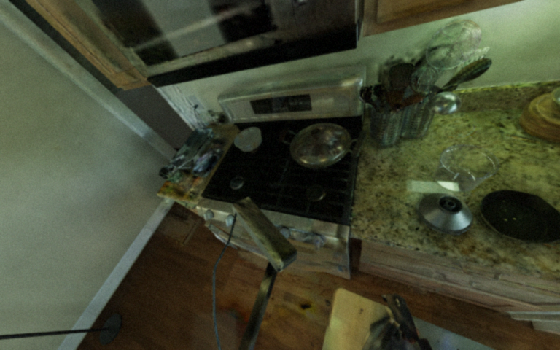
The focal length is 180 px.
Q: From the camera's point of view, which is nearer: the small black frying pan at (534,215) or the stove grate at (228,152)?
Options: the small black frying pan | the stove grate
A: the small black frying pan
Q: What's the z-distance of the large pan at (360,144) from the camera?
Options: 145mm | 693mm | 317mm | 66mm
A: 693mm
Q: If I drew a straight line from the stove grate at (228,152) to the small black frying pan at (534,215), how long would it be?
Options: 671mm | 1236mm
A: 1236mm
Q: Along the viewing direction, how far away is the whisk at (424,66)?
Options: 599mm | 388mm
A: 599mm
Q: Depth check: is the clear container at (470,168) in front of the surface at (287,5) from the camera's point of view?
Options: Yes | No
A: No
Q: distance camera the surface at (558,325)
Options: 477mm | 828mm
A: 828mm
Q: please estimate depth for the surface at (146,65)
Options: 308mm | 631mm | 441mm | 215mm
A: 631mm
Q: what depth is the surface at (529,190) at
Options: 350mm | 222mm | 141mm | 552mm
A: 552mm
